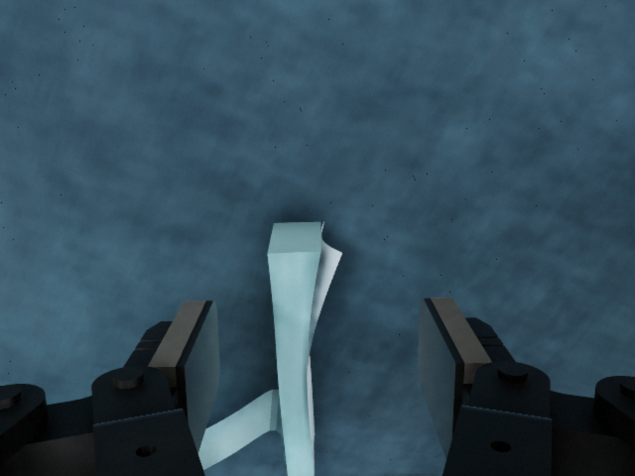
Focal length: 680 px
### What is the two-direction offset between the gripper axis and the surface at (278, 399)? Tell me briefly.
The gripper should go 1.2 cm left and 3.7 cm down.

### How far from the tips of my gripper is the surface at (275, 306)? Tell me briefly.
2.5 cm in a straight line.

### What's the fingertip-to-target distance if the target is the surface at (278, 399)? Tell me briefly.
I estimate 5.8 cm.

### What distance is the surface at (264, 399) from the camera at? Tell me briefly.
I'd estimate 20.8 cm.

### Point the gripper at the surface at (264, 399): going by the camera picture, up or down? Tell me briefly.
Nudge it down.

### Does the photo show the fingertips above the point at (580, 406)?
Yes.

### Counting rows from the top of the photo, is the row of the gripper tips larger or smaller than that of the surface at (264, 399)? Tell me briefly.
The row number is smaller for the gripper tips.

